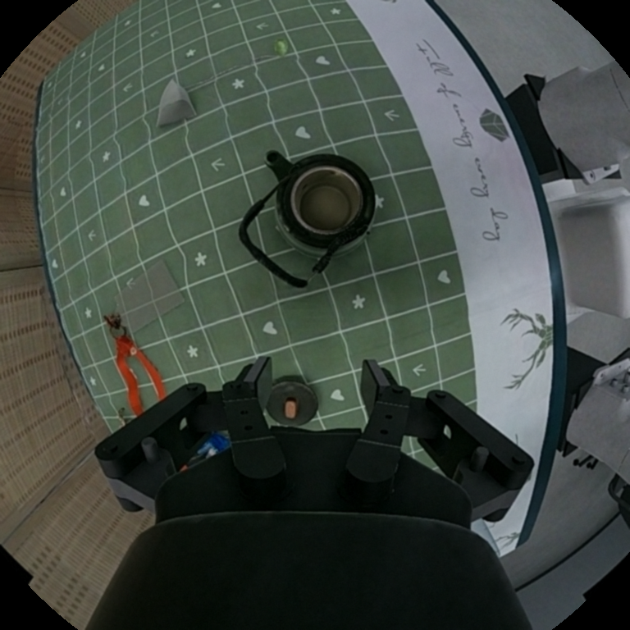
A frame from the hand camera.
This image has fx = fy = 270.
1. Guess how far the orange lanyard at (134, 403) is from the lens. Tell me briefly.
The orange lanyard at (134, 403) sits 29.3 cm from the camera.
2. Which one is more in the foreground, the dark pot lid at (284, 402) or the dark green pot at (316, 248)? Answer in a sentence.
The dark pot lid at (284, 402) and the dark green pot at (316, 248) differ in depth, and the closer of them is the dark green pot.
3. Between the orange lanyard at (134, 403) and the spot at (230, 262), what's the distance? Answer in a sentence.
A string stretched from the orange lanyard at (134, 403) to the spot at (230, 262) would measure 23.2 cm.
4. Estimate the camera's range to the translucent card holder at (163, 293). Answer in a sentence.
In this image, the depth of the translucent card holder at (163, 293) is roughly 27.0 cm.
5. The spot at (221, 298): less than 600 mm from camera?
Yes
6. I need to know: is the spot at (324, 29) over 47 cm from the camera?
No
